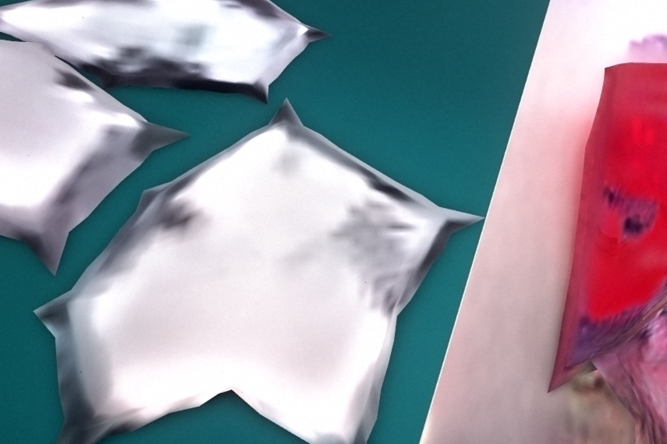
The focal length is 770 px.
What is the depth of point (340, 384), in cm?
32.7
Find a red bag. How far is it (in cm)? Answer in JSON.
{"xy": [636, 153], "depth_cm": 135.6}
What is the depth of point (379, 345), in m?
0.344
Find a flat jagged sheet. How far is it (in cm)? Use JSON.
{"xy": [257, 260], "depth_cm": 36.5}
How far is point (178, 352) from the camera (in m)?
0.326
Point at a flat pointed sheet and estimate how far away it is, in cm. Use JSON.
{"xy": [213, 30], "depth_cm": 48.7}
